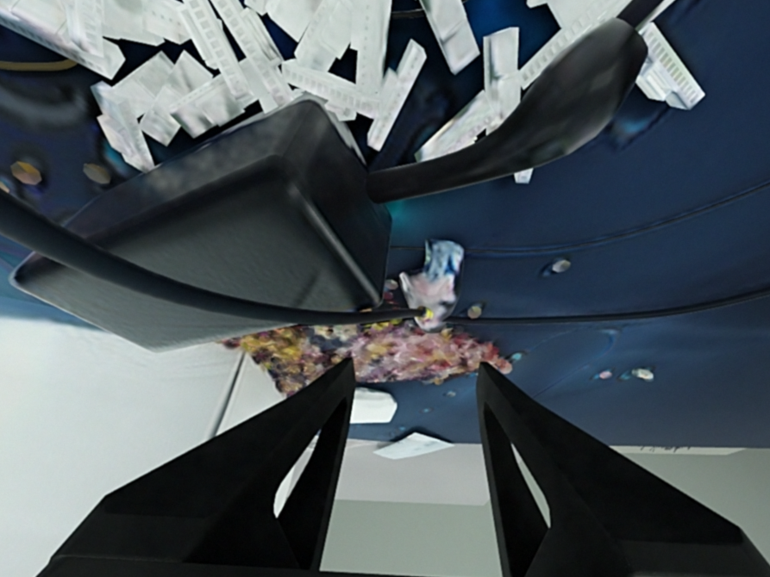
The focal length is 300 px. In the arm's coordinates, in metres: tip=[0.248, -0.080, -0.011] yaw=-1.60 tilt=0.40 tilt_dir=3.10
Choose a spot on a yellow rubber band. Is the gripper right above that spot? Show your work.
Yellow rubber band: pixel (68, 63)
Where the gripper would land: (419, 252)
Error right in the image ≈ -0.111 m
Error up in the image ≈ 0.079 m
Image right, in the arm's axes = (cos(yaw), sin(yaw)) = (cos(-1.60), sin(-1.60)) = (-0.029, -1.000)
Image up, in the arm's axes = (-sin(yaw), cos(yaw)) = (1.000, -0.029)
Move = error right * image right + error up * image up = -0.111 * (-0.029, -1.000) + 0.079 * (1.000, -0.029) = (0.082, 0.109) m
New position = tip + move = (0.248, -0.080) + (0.082, 0.109) = (0.330, 0.029) m
Distance to move = sqrt(0.082^2 + 0.109^2) = 0.136 m
Lined up (within 0.02 m)? 0.136 >= 0.02, so no
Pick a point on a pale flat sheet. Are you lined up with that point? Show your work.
Pale flat sheet: pixel (411, 447)
Where the gripper would land: (419, 252)
Error right in the image ≈ -0.006 m
Error up in the image ≈ -0.364 m
Image right, in the arm's axes = (cos(yaw), sin(yaw)) = (cos(-1.60), sin(-1.60)) = (-0.029, -1.000)
Image up, in the arm's axes = (-sin(yaw), cos(yaw)) = (1.000, -0.029)
Move = error right * image right + error up * image up = -0.006 * (-0.029, -1.000) + (-0.364) * (1.000, -0.029) = (-0.364, 0.017) m
New position = tip + move = (0.248, -0.080) + (-0.364, 0.017) = (-0.116, -0.063) m
Distance to move = sqrt((-0.364)^2 + 0.017^2) = 0.364 m
Lined up (within 0.02 m)? 0.364 >= 0.02, so no
